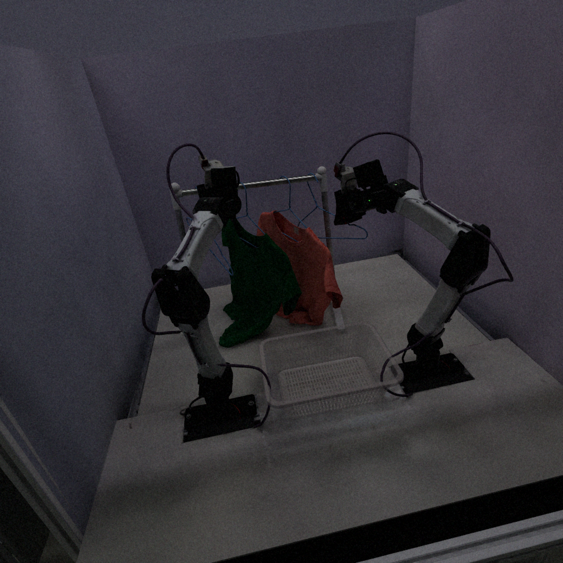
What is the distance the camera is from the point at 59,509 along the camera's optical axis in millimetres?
721

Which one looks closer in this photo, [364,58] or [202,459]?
[202,459]

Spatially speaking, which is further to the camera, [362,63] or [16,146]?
[362,63]

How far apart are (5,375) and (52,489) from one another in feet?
0.831

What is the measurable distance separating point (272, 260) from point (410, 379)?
0.540 meters

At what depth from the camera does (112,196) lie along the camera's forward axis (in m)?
1.310

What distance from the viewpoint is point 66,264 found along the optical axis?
0.908 m

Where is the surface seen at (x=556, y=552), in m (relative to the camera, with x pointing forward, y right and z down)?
(1.289, 0.965, 0.953)

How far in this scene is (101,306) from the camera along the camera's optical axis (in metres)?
1.070

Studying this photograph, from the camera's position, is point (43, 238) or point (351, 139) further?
point (351, 139)

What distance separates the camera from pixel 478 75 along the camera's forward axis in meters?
1.087

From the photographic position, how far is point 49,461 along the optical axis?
717 mm

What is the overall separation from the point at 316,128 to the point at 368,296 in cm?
70.2

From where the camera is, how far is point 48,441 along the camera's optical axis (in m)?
0.723

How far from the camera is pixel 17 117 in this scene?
809mm

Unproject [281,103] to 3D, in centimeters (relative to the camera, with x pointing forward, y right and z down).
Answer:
(140.1, 0.1, -68.1)

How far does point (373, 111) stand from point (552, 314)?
0.978 meters
